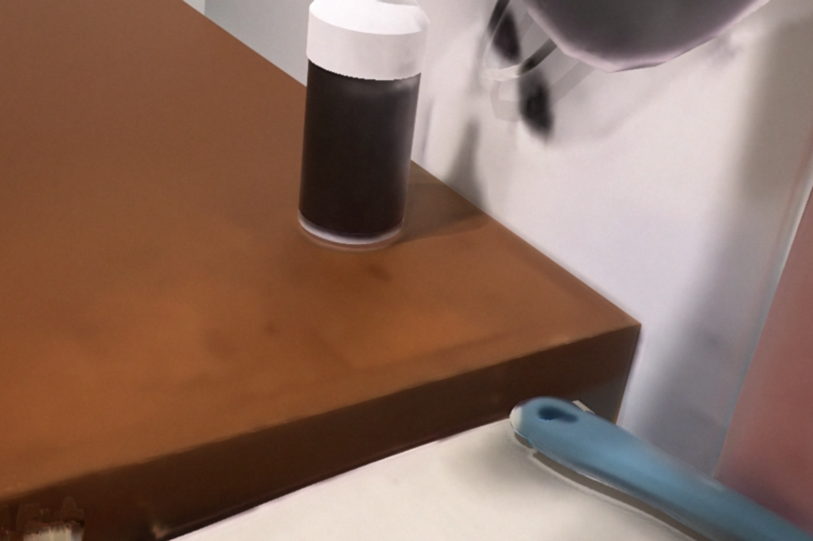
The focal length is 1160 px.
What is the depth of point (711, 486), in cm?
40.1
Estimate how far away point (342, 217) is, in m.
0.501
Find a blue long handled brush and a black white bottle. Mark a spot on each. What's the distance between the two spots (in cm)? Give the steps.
Blue long handled brush: at (728, 519), depth ~ 38.8 cm
Black white bottle: at (375, 59), depth ~ 46.4 cm
Offset in the image plane ~ 21.4 cm
Depth offset = 46.4 - 38.8 = 7.6 cm
Straight-line distance = sqrt(offset in the image plane**2 + depth offset**2) = sqrt(21.4**2 + 7.6**2) = 22.7 cm
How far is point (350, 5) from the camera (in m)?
0.460
